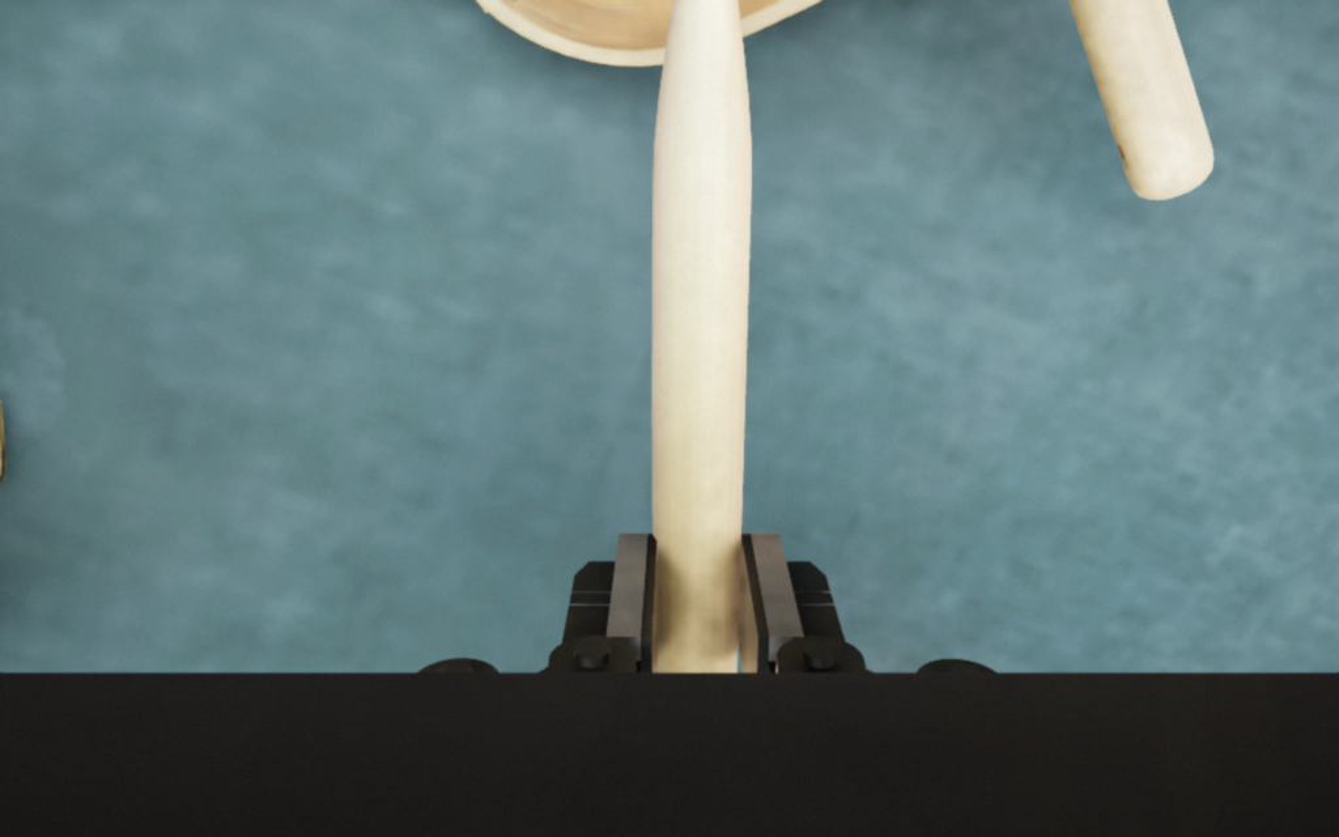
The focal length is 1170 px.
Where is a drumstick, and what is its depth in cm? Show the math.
Position in the image: (708, 447)
Opposite edges: (652, 336), (746, 336)
Size in pixels = 746 - 652 = 94 px
Actual size ≈ 1.5 cm
Depth = focal length · actual size / size in pixels = 1170 · 1.5 / 94 = 18.7 cm
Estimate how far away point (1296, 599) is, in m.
0.321
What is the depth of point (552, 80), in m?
0.273
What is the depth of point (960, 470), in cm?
30.8
